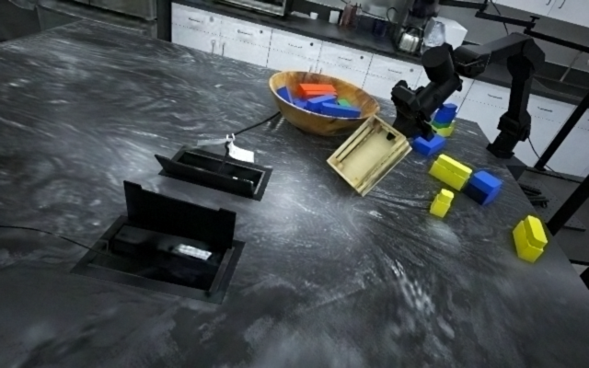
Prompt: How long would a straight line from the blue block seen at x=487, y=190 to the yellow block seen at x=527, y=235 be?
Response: It comes to 15.7 centimetres.

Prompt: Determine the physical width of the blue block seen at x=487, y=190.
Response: Something like 7.7 centimetres.

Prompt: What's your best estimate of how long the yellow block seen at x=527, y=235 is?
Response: Probably 9.5 centimetres.

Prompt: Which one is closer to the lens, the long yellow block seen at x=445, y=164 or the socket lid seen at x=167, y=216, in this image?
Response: The closer one is the socket lid.

